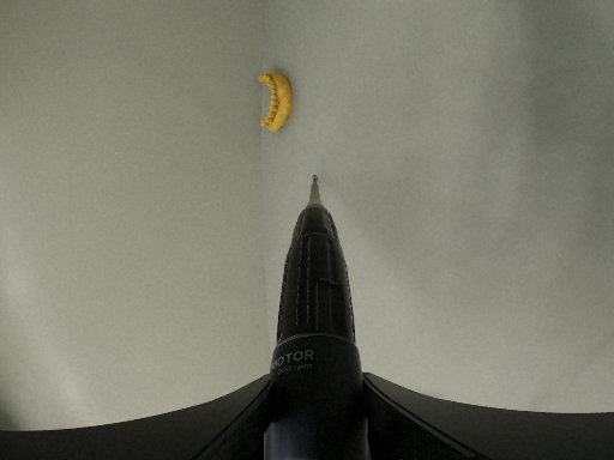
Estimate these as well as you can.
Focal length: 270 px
Could you check if point x=154, y=278 is closer to the camera than 19 cm?
Options: Yes | No
Answer: No
Let me know the depth of point x=221, y=1.
Options: 9.6 cm | 4.5 cm | 2.1 cm | 20.4 cm
Answer: 20.4 cm
How far is the yellow dental model at pixel x=275, y=82 from where the picture was taken?
Options: 32.8 cm | 22.6 cm | 15.6 cm
Answer: 22.6 cm
If you stretched a string from point x=31, y=308 straight to the yellow dental model at pixel x=275, y=82, how long would it be?
Options: 54.5 cm | 34.4 cm
Answer: 34.4 cm
Which of these two is further from the camera: the black rotary handpiece at pixel x=315, y=337, point x=71, y=127?
Options: point x=71, y=127 | the black rotary handpiece at pixel x=315, y=337
Answer: point x=71, y=127
camera to point x=217, y=387 distance pls
Options: 164.3 cm | 357.4 cm | 34.7 cm | 75.5 cm
Answer: 34.7 cm
Does point x=101, y=36 fall at a range of less than 6.3 cm from the camera?
Options: Yes | No
Answer: No
